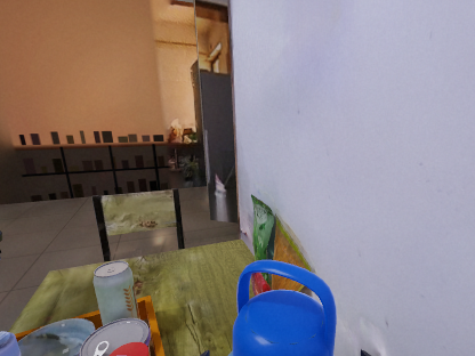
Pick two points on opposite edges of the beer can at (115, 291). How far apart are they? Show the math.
Physical size ≈ 10.7 cm
Endpoints: (110, 262), (120, 319)
Apparent size = √((120 − 110)² + (319 − 262)²) = 58 px
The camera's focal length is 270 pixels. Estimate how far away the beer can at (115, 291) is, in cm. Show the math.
Distance from the camera = focal length × physical size ÷ apparent size = 270 × 10.7 ÷ 58 = 49.8 cm
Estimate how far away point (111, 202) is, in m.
1.18
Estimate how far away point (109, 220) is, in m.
1.19
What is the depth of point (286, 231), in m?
0.61
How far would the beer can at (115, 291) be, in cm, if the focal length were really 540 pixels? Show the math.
Distance from the camera = focal length × physical size ÷ apparent size = 540 × 10.7 ÷ 58 = 99.6 cm
